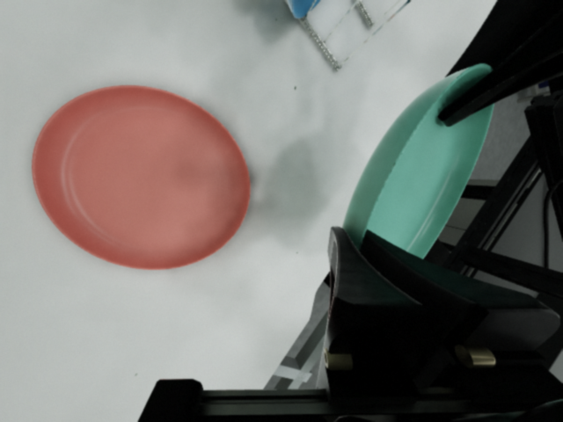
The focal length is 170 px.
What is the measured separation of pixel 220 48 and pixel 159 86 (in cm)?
8.3

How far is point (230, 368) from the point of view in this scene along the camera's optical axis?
11.84 inches

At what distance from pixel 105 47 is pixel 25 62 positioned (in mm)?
66

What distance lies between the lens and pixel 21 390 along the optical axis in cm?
20.8

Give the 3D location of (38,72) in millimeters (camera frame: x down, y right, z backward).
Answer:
(-130, -228, -162)

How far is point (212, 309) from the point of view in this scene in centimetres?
26.7

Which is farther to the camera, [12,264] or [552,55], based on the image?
[12,264]

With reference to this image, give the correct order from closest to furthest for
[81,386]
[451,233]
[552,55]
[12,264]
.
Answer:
[552,55]
[12,264]
[81,386]
[451,233]

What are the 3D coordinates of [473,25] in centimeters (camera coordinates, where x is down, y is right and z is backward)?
(-34.5, 35.6, -32.0)

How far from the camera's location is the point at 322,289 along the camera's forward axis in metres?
1.327

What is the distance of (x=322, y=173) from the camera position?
0.281m

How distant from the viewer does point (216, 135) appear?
0.697 feet

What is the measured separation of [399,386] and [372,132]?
1.097 feet

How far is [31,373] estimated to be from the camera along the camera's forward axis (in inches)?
8.19

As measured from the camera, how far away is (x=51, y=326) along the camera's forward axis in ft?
0.673

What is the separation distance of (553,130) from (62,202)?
0.703m

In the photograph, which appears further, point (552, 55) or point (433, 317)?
point (552, 55)
